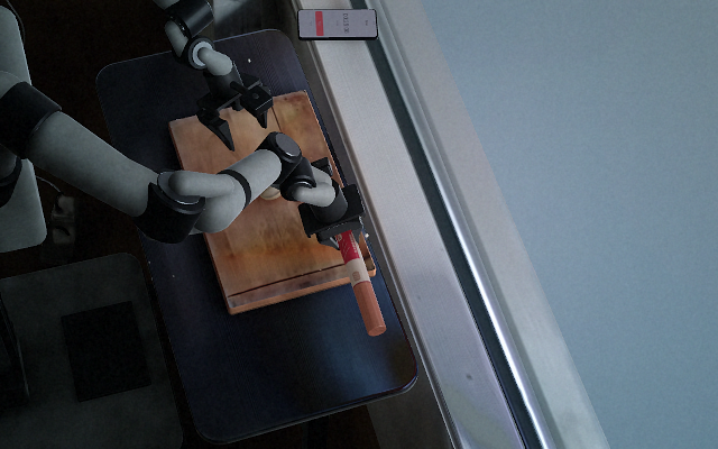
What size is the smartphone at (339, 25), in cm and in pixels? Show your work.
Real span ≈ 15.6 cm
Opposite edges: (297, 25), (378, 25)
Span in pixels = 378 - 297 = 81 px
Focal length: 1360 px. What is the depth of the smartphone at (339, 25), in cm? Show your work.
Distance = focal length * real span / span in pixels = 1360 * 15.6 / 81 = 261.9 cm
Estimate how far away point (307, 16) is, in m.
2.63
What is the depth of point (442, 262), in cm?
237.8
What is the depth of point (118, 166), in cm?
179.7
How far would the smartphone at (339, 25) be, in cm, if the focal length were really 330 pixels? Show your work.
Distance = focal length * real span / span in pixels = 330 * 15.6 / 81 = 63.6 cm
